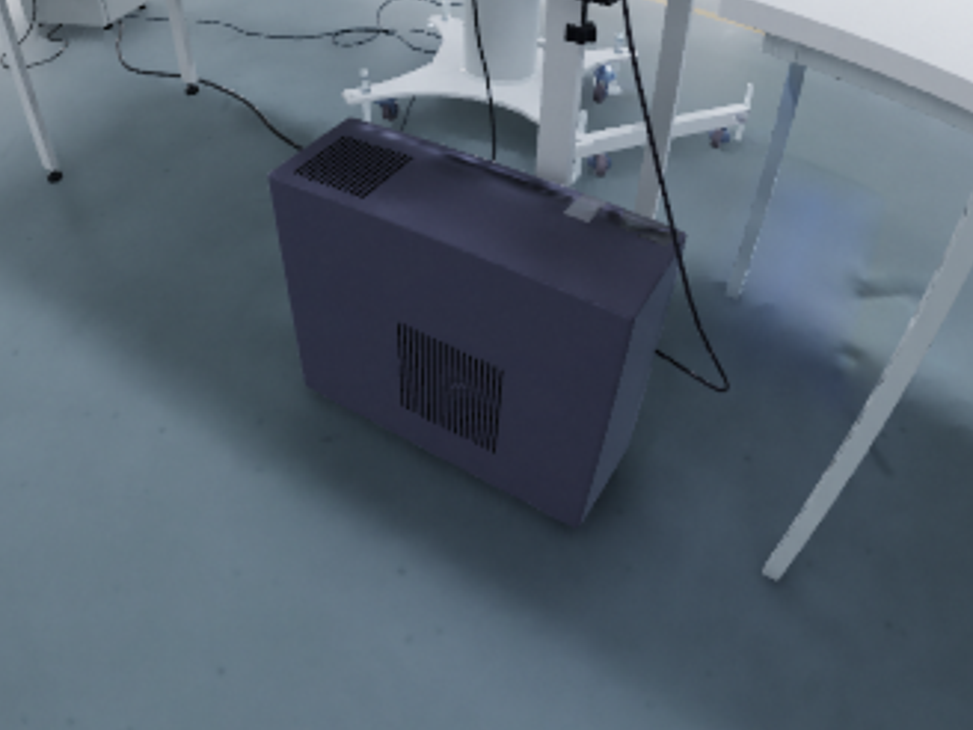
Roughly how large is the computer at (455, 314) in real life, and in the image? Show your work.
Physical size ≈ 51.5 cm
Endpoints: (282, 252), (646, 384)
Size in the image = √((646 − 282)² + (384 − 252)²) = 387 px
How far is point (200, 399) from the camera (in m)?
1.29
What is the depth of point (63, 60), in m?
2.34
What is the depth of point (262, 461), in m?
1.20
